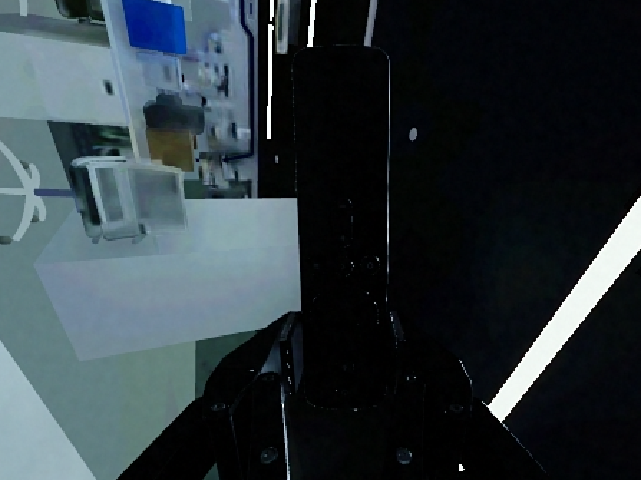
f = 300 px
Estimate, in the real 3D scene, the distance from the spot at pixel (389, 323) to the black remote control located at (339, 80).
96 mm
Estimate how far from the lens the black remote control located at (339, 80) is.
112 mm
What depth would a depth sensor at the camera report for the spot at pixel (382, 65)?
111 mm
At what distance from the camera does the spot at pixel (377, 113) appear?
114 mm
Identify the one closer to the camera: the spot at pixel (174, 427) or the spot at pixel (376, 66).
the spot at pixel (174, 427)
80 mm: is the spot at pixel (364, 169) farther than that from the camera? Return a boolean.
true
